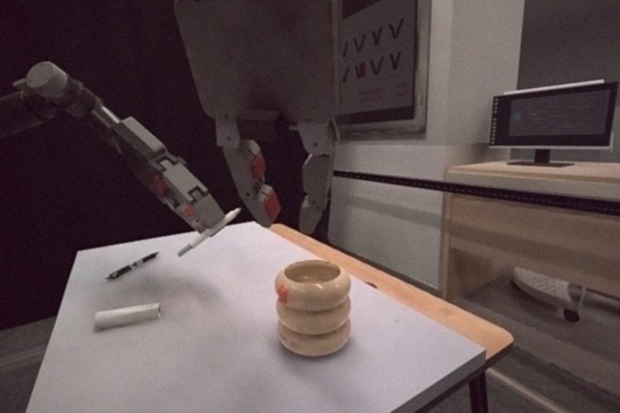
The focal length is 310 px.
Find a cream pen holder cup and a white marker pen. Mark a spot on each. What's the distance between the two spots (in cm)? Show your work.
Cream pen holder cup: pixel (320, 317), depth ≈ 38.6 cm
White marker pen: pixel (202, 236), depth ≈ 52.9 cm
Offset in the image plane ≈ 20.8 cm
Depth offset = 52.9 - 38.6 = 14.3 cm
Distance = √(offset in the image plane² + depth offset²) = √(20.8² + 14.3²) = 25.2 cm
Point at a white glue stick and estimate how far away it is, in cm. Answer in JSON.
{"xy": [124, 316], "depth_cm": 48.4}
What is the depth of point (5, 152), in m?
1.44
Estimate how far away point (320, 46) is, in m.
0.26
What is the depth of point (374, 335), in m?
0.44
